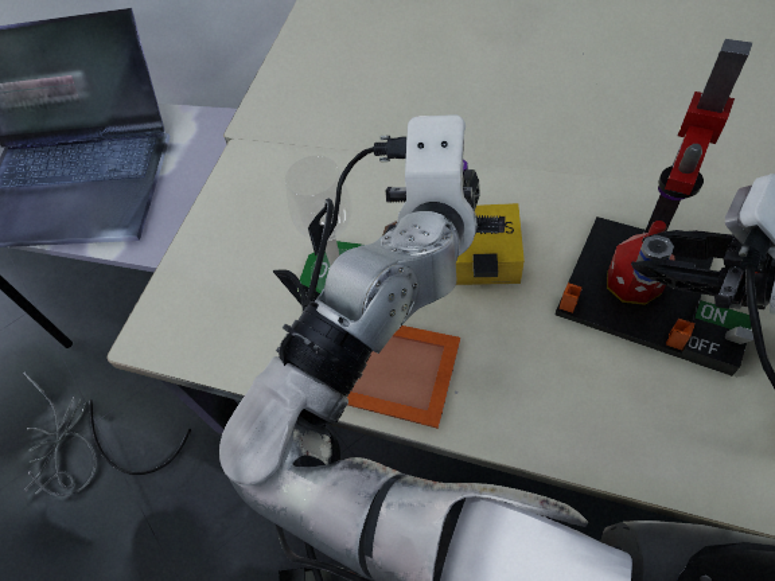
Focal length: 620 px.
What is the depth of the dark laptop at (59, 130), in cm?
118.8
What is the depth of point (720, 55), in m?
0.50
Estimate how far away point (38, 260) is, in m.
1.99
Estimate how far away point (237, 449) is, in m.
0.43
